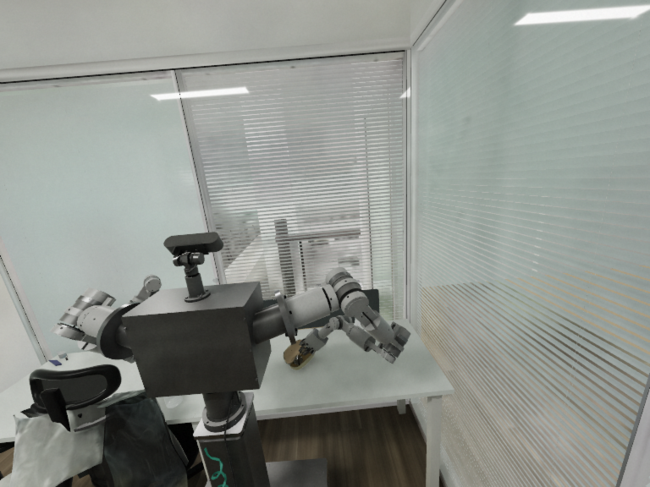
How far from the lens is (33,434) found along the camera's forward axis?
2.841 ft

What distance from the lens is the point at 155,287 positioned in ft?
3.662

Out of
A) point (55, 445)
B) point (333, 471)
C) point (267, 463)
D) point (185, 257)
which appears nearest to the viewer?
point (185, 257)

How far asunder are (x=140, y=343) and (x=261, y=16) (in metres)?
1.547

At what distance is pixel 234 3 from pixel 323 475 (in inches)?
91.34

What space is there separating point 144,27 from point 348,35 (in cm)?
103.3

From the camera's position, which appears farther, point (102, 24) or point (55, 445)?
point (102, 24)

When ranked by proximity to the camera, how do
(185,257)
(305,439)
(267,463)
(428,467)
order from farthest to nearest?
(305,439) → (428,467) → (267,463) → (185,257)

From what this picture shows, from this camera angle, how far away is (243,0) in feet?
4.021

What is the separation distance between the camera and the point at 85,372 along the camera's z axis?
2.872 feet

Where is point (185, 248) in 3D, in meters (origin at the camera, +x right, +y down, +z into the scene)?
(-0.390, 0.013, 0.687)

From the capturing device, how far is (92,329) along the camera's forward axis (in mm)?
727

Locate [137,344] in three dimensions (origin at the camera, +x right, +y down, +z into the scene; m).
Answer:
(-0.496, 0.268, 0.649)

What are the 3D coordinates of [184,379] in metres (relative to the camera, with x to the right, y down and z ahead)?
(-0.387, 0.375, 0.678)

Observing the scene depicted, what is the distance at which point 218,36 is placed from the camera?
4.132 ft

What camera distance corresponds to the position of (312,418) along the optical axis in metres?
1.854

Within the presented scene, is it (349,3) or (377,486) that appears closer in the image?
(349,3)

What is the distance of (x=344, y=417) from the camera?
72.63 inches

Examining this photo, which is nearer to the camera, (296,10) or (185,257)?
(185,257)

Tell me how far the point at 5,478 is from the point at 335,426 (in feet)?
5.638

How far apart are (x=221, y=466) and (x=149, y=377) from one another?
34.2 centimetres

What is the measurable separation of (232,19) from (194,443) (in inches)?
86.44

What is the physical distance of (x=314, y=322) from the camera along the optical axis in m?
1.664
